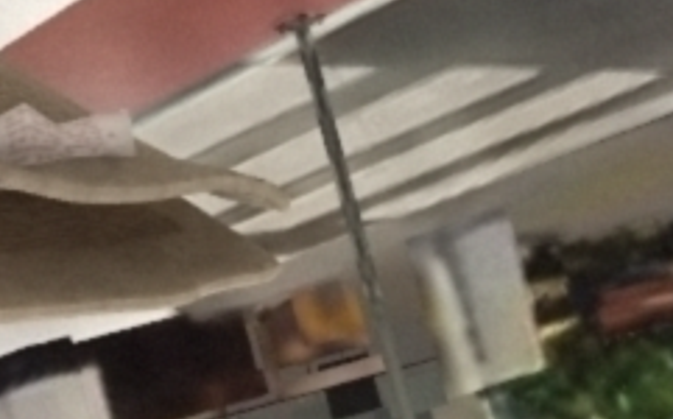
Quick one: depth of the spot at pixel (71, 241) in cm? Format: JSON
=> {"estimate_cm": 25.0}
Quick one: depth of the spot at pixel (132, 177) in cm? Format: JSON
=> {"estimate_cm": 23.6}
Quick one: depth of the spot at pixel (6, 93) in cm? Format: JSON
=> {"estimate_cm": 27.7}
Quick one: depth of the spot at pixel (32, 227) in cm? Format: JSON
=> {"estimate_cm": 25.0}
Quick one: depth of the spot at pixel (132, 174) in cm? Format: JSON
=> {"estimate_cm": 23.7}
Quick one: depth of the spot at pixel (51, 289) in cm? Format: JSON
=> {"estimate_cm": 22.7}
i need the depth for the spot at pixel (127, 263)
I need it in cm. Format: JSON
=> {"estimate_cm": 24.9}
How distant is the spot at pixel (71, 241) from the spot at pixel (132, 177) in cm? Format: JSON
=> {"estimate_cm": 2.2}
